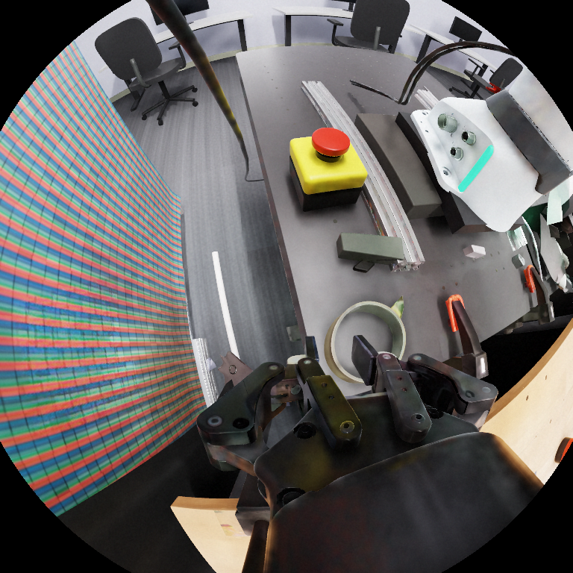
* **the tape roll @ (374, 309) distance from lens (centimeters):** 22
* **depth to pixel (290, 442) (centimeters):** 6
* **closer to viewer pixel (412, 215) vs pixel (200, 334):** pixel (412, 215)
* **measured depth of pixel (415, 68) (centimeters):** 13
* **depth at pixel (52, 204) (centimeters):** 26
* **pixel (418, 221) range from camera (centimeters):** 26
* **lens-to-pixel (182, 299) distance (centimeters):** 91
